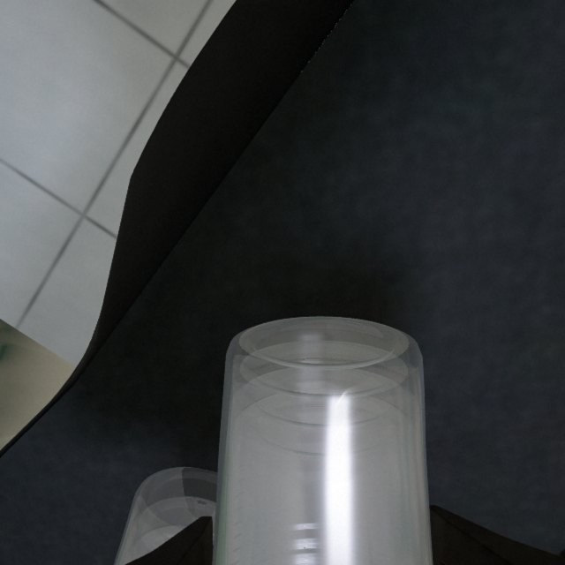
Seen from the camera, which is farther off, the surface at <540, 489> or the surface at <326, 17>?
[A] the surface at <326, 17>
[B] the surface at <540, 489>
[B] the surface at <540, 489>
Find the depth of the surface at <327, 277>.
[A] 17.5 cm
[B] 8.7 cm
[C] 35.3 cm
[A] 17.5 cm
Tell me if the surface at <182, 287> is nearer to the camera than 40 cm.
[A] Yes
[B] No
[A] Yes
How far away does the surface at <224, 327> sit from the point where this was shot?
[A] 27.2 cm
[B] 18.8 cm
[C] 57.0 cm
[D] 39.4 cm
[B] 18.8 cm
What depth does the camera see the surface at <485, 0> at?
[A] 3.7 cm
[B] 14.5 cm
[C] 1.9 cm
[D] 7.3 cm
[B] 14.5 cm
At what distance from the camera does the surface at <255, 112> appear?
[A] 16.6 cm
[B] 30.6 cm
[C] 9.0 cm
[A] 16.6 cm
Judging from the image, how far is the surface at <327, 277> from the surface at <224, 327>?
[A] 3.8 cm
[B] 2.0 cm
[A] 3.8 cm
